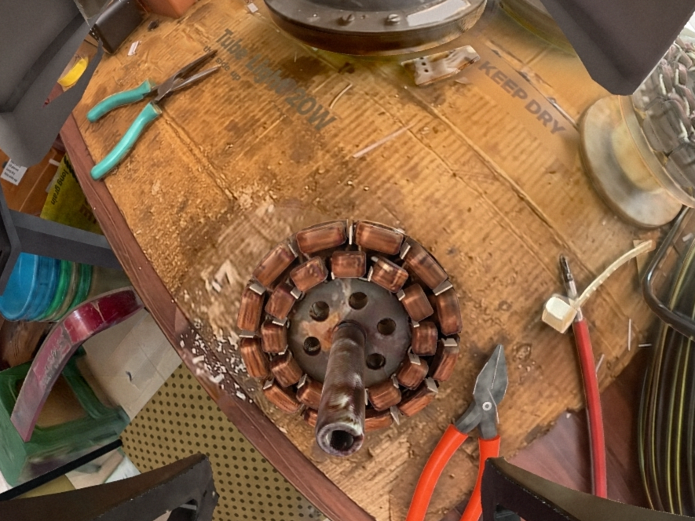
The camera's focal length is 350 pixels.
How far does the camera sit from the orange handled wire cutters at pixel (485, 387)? The depth is 20.8cm.
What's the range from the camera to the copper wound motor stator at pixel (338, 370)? Close to 13.5cm.
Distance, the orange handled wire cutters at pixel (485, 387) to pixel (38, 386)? Roughly 61.2cm.
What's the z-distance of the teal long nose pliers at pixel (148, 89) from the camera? Approximately 28.0cm.
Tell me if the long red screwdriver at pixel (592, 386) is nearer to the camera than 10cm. no
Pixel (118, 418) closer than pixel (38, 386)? no
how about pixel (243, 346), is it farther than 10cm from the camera yes
